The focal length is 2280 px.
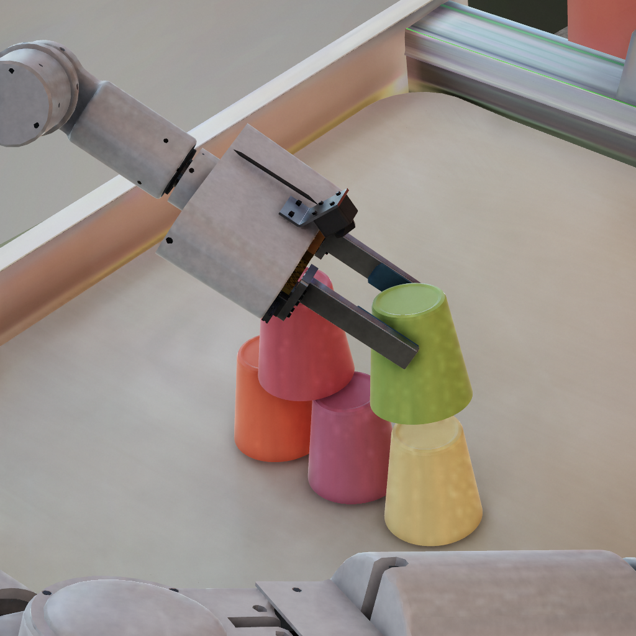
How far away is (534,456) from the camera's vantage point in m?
1.805

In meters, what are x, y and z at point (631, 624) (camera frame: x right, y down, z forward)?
(0.127, 0.124, 0.924)

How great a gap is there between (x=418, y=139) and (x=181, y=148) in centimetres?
63.2

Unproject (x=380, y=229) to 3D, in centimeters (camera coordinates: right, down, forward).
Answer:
(5.7, -8.1, 209.0)

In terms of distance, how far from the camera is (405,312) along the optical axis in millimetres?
1617

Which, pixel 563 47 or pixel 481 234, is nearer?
pixel 481 234

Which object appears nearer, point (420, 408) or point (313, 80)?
point (420, 408)

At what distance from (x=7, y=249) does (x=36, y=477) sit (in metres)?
0.252

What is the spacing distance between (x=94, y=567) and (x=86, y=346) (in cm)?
29.2

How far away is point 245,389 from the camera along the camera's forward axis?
1804mm

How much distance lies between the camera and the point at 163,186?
5.304 feet

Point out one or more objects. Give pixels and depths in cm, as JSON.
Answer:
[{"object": "yellow plastic cup", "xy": [428, 505], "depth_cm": 170.9}]

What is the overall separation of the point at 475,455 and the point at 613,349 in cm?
17.7

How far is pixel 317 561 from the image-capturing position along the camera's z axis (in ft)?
5.661

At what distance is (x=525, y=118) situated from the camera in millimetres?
2234

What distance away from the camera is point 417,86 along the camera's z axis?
231.9 centimetres

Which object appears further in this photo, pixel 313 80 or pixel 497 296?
pixel 313 80

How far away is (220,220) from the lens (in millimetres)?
1573
